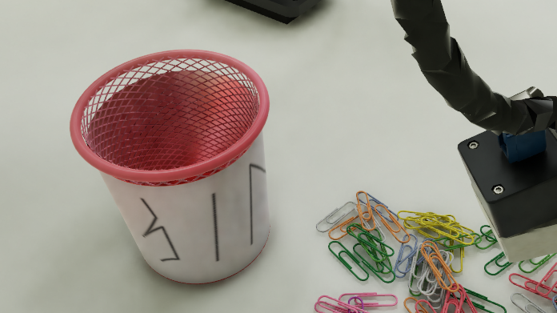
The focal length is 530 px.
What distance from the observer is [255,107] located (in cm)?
27.3

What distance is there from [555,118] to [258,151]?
139 mm

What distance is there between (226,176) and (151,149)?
9.0 centimetres

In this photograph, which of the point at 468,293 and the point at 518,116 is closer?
the point at 518,116

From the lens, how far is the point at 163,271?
0.291 metres

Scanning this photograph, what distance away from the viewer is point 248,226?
278mm

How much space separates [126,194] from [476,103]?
16.6 centimetres

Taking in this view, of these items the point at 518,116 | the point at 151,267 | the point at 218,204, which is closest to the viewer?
the point at 518,116

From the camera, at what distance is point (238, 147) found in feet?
0.757

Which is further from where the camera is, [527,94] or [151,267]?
[151,267]

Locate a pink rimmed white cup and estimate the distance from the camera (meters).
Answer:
(203, 162), 0.224 meters

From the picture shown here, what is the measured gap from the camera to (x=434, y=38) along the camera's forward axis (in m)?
0.115

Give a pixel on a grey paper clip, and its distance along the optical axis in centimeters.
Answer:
(338,218), 31.9 centimeters

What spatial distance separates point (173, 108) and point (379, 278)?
0.490 feet

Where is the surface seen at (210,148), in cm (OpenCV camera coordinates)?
(-4.2, -0.5, 32.8)

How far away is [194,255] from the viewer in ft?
0.893

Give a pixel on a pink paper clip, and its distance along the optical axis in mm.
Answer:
(387, 305), 277 mm

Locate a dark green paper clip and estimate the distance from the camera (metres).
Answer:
(342, 260), 0.298 metres

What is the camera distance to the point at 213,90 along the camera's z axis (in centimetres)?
29.6

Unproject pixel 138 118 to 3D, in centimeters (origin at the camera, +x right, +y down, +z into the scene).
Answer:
(-7.8, -2.1, 29.7)

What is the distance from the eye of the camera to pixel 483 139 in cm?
18.7
